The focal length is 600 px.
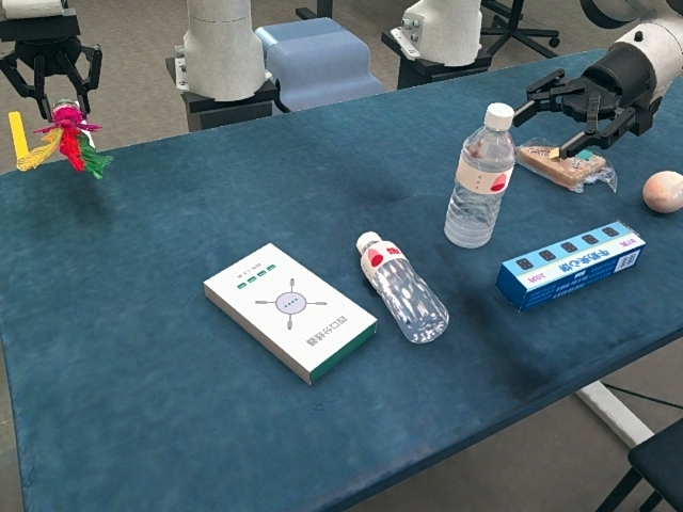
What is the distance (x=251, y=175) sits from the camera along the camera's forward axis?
957mm

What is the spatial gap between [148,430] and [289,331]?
181mm

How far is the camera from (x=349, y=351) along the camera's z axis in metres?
0.69

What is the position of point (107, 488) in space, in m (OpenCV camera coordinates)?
(-0.219, 0.217, 0.557)

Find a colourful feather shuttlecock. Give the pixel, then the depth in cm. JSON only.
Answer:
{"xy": [68, 143], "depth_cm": 81.9}

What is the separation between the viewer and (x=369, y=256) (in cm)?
75.1

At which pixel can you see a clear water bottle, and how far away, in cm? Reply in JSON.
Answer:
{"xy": [491, 152], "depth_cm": 73.4}

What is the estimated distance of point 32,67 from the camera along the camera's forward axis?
814 mm

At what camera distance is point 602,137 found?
0.76 meters

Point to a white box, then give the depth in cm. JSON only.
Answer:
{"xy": [261, 293], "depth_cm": 72.4}

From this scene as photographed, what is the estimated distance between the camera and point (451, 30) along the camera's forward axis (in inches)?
48.69

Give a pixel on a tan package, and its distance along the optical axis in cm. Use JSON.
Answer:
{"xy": [592, 169], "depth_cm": 98.0}

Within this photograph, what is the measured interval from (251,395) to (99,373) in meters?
0.17

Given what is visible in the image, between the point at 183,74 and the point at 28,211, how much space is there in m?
0.45

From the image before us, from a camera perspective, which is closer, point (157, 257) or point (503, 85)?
point (157, 257)

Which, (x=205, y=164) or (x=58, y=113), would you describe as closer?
(x=58, y=113)

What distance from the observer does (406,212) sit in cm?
90.2

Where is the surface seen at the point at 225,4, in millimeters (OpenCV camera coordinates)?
(-196, -425, 1010)

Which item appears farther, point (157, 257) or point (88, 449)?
point (157, 257)

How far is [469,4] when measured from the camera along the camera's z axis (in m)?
1.21

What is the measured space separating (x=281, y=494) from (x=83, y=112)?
62.5 cm

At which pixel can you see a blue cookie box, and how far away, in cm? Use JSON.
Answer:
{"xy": [541, 269], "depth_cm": 75.5}
